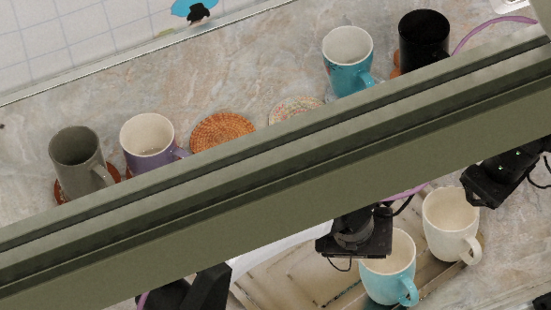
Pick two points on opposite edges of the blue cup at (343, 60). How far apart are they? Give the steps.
Physical span ≈ 8.2 cm
Edge pixels: (324, 67), (373, 51)
Span in pixels = √((373 - 324)² + (67 - 51)²) = 52 px
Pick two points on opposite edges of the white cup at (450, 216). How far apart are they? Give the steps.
Physical span ≈ 11.4 cm
Edge pixels: (449, 185), (453, 261)
Span in pixels = √((453 - 449)² + (261 - 185)²) = 76 px
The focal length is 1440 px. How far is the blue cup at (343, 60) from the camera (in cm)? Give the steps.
Distance = focal length · physical span / span in pixels = 1440 · 8.2 / 52 = 227.1 cm
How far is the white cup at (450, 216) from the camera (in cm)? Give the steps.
Distance = focal length · physical span / span in pixels = 1440 · 11.4 / 76 = 216.0 cm
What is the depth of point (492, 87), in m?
1.092
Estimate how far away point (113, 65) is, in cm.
246.8
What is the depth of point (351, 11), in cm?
245.4
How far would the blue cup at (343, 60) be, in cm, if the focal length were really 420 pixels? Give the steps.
Distance = focal length · physical span / span in pixels = 420 · 8.2 / 52 = 66.2 cm
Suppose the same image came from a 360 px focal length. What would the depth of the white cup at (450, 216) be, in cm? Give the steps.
Distance = focal length · physical span / span in pixels = 360 · 11.4 / 76 = 54.0 cm
